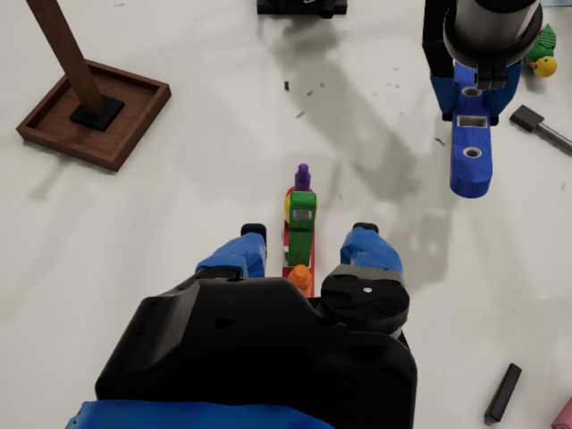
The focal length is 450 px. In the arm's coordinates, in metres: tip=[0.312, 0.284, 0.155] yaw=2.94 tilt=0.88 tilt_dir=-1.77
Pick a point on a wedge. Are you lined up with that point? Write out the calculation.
Wedge: at (505, 385)
Spot straight below the gripper: (288, 336)
Gap right in the image: about 0.147 m
Gap up in the image: about -0.030 m
Image right, in the arm's axes = (cos(yaw), sin(yaw)) = (cos(2.94), sin(2.94)) = (-0.980, 0.200)
Image up, in the arm's axes = (-sin(yaw), cos(yaw)) = (-0.200, -0.980)
Move = gap right * image right + gap up * image up = 0.147 * (-0.980, 0.200) + (-0.030) * (-0.200, -0.980) = (-0.138, 0.059) m
Target = tip + move = (0.312, 0.284) + (-0.138, 0.059) = (0.174, 0.343) m
Distance to move = sqrt((-0.138)^2 + 0.059^2) = 0.150 m
Lined up (within 0.02 m)? 0.150 >= 0.02, so no
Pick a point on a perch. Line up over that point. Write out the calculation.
Perch: at (75, 121)
Spot straight below the gripper: (288, 336)
Gap right in the image: about -0.197 m
Gap up in the image: about 0.200 m
Image right, in the arm's axes = (cos(yaw), sin(yaw)) = (cos(2.94), sin(2.94)) = (-0.980, 0.200)
Image up, in the arm's axes = (-sin(yaw), cos(yaw)) = (-0.200, -0.980)
Move = gap right * image right + gap up * image up = -0.197 * (-0.980, 0.200) + 0.200 * (-0.200, -0.980) = (0.153, -0.235) m
Target = tip + move = (0.312, 0.284) + (0.153, -0.235) = (0.465, 0.049) m
Distance to move = sqrt(0.153^2 + (-0.235)^2) = 0.280 m
Lined up already (within 0.02 m)? 0.280 >= 0.02, so no
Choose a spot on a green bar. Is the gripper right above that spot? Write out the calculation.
Green bar: at (307, 209)
Spot straight below the gripper: (288, 336)
Gap right in the image: about 0.010 m
Gap up in the image: about 0.055 m
Image right, in the arm's axes = (cos(yaw), sin(yaw)) = (cos(2.94), sin(2.94)) = (-0.980, 0.200)
Image up, in the arm's axes = (-sin(yaw), cos(yaw)) = (-0.200, -0.980)
Move = gap right * image right + gap up * image up = 0.010 * (-0.980, 0.200) + 0.055 * (-0.200, -0.980) = (-0.021, -0.052) m
Target = tip + move = (0.312, 0.284) + (-0.021, -0.052) = (0.291, 0.232) m
Distance to move = sqrt((-0.021)^2 + (-0.052)^2) = 0.056 m
Lined up (within 0.02 m)? 0.056 >= 0.02, so no
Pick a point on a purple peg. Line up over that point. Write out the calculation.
Purple peg: at (305, 184)
Spot straight below the gripper: (288, 336)
Gap right in the image: about 0.011 m
Gap up in the image: about 0.091 m
Image right, in the arm's axes = (cos(yaw), sin(yaw)) = (cos(2.94), sin(2.94)) = (-0.980, 0.200)
Image up, in the arm's axes = (-sin(yaw), cos(yaw)) = (-0.200, -0.980)
Move = gap right * image right + gap up * image up = 0.011 * (-0.980, 0.200) + 0.091 * (-0.200, -0.980) = (-0.029, -0.087) m
Target = tip + move = (0.312, 0.284) + (-0.029, -0.087) = (0.283, 0.197) m
Distance to move = sqrt((-0.029)^2 + (-0.087)^2) = 0.092 m
Lined up already (within 0.02 m)? 0.092 >= 0.02, so no
